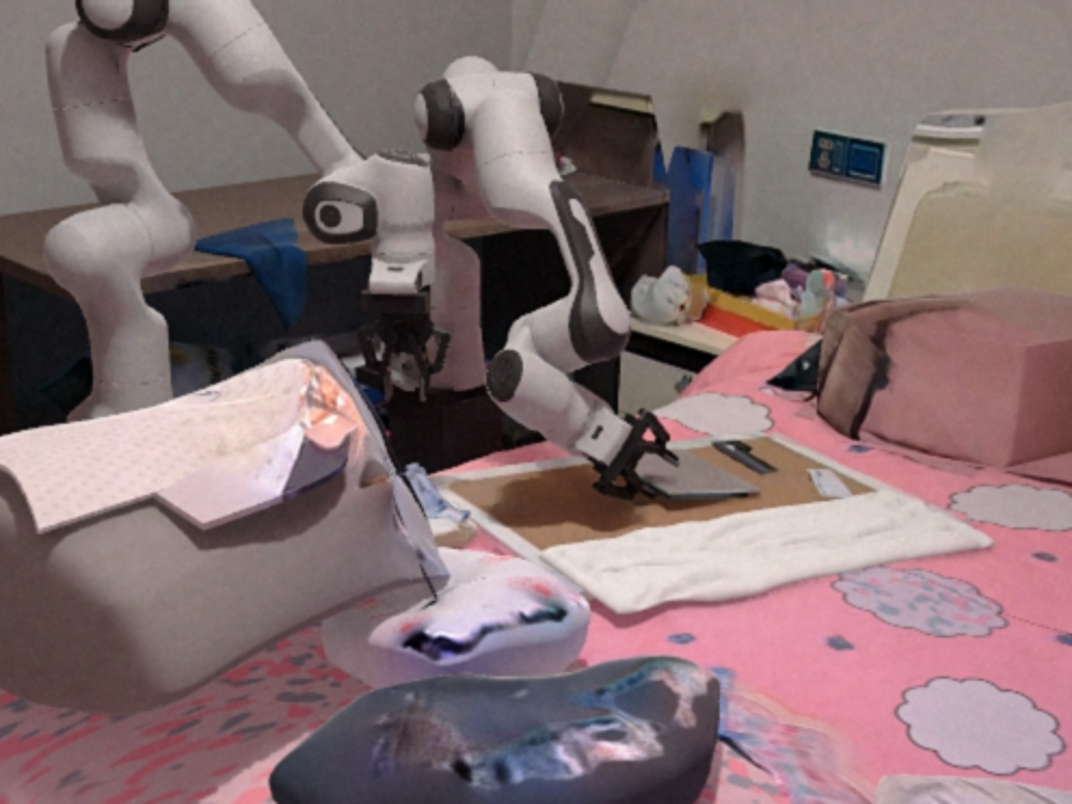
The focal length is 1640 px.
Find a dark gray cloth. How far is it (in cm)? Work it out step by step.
Pixel: (630, 774)
Opposite edges: (270, 791), (714, 748)
Size in the image = √((714 - 270)² + (791 - 748)²) = 446 px
Physical size ≈ 42.6 cm
Depth = focal length × physical size / size in the image = 1640 × 42.6 / 446 = 156.6 cm
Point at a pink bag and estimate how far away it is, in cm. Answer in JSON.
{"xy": [975, 370], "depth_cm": 250.3}
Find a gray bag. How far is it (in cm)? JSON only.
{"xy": [156, 608], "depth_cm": 155.3}
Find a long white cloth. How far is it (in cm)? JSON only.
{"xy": [781, 552], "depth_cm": 217.1}
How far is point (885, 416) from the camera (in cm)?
261.0
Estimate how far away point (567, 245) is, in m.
2.197
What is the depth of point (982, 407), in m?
2.514
